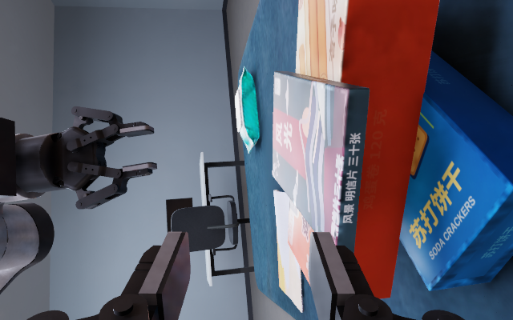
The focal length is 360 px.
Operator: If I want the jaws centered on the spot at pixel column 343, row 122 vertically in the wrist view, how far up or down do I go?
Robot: Up 3.8 centimeters.
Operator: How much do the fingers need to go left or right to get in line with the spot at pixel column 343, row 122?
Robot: Right 4.7 centimeters.
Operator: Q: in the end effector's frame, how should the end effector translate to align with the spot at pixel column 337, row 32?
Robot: Right 5.0 centimeters, up 8.2 centimeters.
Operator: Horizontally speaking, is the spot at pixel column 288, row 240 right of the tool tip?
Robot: Yes.
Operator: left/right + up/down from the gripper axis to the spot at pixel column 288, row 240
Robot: Right 3.4 centimeters, down 10.4 centimeters.
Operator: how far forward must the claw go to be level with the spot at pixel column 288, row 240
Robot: Around 18.2 centimeters.
